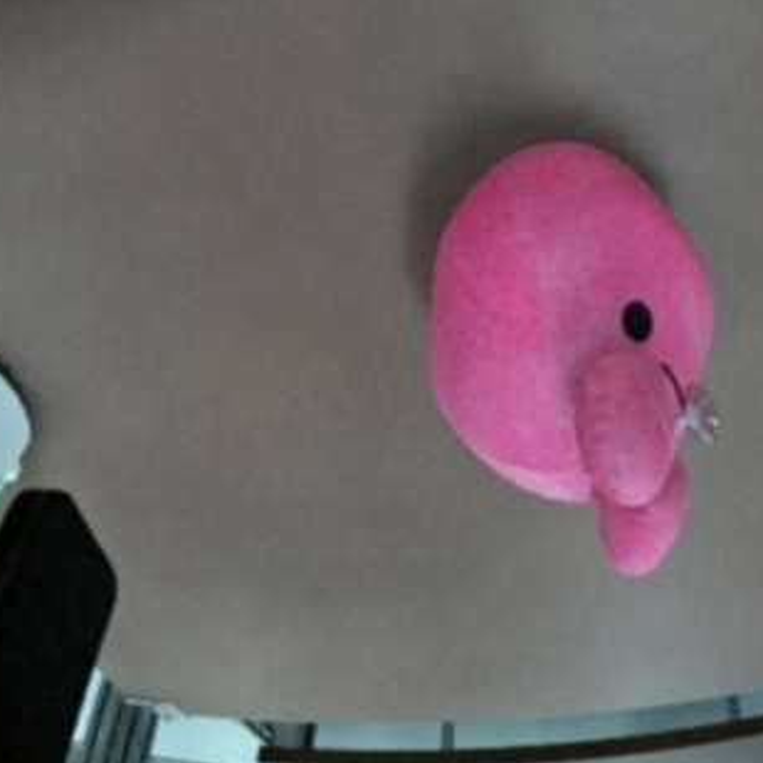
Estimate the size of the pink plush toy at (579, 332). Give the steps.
Real size ≈ 16.7 cm
Edges: (447, 225), (713, 441)
Size in pixels = √((713 − 447)² + (441 − 225)²) = 343 px
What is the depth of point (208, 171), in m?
0.41
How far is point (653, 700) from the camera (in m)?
0.85
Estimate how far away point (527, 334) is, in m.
0.32
